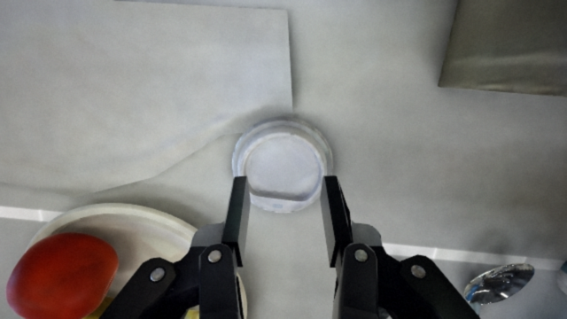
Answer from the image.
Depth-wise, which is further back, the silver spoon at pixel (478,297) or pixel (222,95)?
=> the silver spoon at pixel (478,297)
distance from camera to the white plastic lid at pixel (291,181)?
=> approximately 238 millimetres
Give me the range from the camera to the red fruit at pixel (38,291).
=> approximately 210 millimetres
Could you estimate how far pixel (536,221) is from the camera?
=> approximately 263 millimetres
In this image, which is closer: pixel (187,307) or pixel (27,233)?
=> pixel (187,307)
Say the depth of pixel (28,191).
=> approximately 263 millimetres
